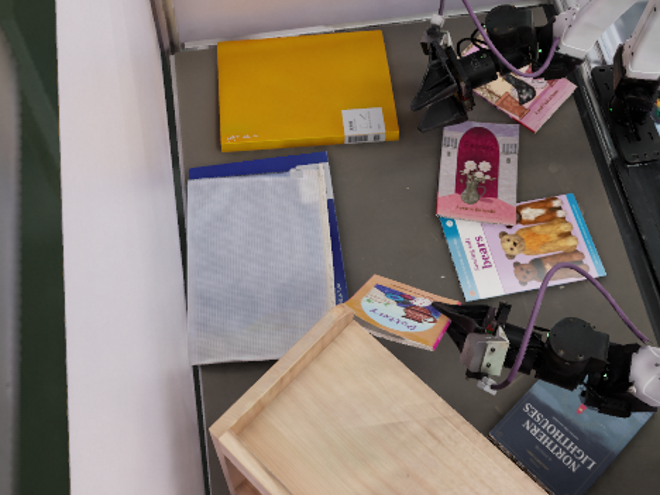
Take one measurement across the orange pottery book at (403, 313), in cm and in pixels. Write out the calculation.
Actual span ≈ 13.2 cm
Edges: (351, 297), (446, 328)
Span in pixels = √((446 - 351)² + (328 - 297)²) = 100 px
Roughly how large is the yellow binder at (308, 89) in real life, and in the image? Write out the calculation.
Actual span ≈ 31.3 cm
Edges: (218, 96), (391, 84)
Span in pixels = √((391 - 218)² + (96 - 84)²) = 173 px
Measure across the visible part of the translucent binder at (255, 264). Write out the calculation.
Actual span ≈ 23.8 cm
Edges: (187, 269), (332, 259)
Span in pixels = √((332 - 187)² + (269 - 259)²) = 145 px
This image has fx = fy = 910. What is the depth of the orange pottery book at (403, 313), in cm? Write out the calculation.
Distance from the camera = focal length × actual span / span in pixels = 910 × 13.2 / 100 = 120.1 cm
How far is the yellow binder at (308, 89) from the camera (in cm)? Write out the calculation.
Distance from the camera = focal length × actual span / span in pixels = 910 × 31.3 / 173 = 164.6 cm
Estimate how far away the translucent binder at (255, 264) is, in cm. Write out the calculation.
Distance from the camera = focal length × actual span / span in pixels = 910 × 23.8 / 145 = 149.4 cm
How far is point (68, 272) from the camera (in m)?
0.53
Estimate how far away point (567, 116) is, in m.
1.61
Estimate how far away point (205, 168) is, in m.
1.60
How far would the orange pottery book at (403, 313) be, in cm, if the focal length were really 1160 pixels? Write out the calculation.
Distance from the camera = focal length × actual span / span in pixels = 1160 × 13.2 / 100 = 153.1 cm
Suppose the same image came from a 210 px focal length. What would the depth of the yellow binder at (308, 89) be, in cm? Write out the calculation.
Distance from the camera = focal length × actual span / span in pixels = 210 × 31.3 / 173 = 38.0 cm
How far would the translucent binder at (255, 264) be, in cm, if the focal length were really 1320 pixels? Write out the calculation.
Distance from the camera = focal length × actual span / span in pixels = 1320 × 23.8 / 145 = 216.7 cm
